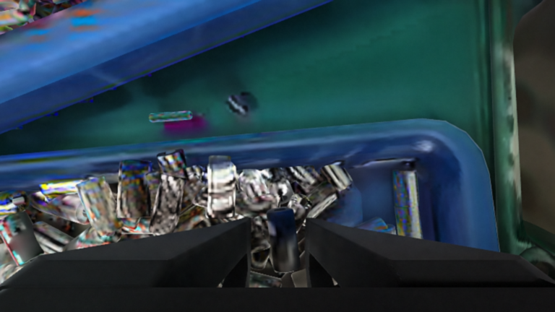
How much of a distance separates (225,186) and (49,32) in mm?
64

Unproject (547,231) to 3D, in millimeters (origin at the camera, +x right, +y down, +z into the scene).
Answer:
(96, 27, 111)

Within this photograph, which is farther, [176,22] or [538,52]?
[538,52]

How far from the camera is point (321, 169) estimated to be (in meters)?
0.125

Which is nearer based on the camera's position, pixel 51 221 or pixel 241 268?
pixel 241 268

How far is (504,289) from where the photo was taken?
1.26 inches

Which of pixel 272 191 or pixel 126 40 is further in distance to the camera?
pixel 272 191

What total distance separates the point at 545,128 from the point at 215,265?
12.3 cm

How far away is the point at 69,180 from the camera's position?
112 millimetres

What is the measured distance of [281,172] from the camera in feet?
0.390

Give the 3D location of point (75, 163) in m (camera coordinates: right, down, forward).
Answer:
(-0.071, 0.003, 0.110)

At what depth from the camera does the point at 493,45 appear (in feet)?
0.427

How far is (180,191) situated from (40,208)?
2.31 inches

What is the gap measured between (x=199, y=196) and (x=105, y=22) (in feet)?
0.197

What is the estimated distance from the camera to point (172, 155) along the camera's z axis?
105mm

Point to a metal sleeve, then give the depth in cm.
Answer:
(279,216), 10.1 cm

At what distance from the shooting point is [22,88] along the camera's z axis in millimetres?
76

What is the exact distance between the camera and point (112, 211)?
0.339ft
